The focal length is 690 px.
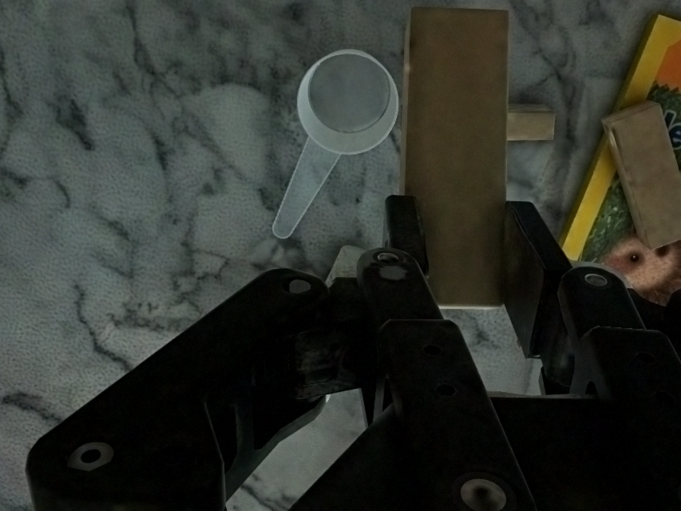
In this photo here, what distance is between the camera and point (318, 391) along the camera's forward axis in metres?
0.126

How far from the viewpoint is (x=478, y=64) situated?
0.171 m

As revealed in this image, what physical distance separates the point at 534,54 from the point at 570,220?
0.303 feet

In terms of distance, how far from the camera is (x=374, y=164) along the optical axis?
376 mm

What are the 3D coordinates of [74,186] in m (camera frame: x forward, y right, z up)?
(0.384, -0.147, 0.038)

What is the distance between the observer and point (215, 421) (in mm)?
109

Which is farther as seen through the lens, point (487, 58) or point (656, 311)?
point (487, 58)

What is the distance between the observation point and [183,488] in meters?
0.079

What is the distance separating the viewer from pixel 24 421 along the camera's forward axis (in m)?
0.437

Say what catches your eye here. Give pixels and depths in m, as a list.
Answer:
- block (473, 160): 0.168 m
- small translucent measuring cup (358, 107): 0.363 m

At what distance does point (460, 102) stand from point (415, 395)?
10.1 cm

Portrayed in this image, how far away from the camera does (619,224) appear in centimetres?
37.5

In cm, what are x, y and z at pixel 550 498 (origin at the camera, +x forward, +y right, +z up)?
(8.3, 2.5, -2.9)

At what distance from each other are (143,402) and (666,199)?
32.9 cm

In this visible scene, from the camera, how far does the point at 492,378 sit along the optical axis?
419 millimetres

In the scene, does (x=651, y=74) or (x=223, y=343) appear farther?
(x=651, y=74)

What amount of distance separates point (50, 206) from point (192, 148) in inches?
3.45

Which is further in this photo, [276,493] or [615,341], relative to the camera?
[276,493]
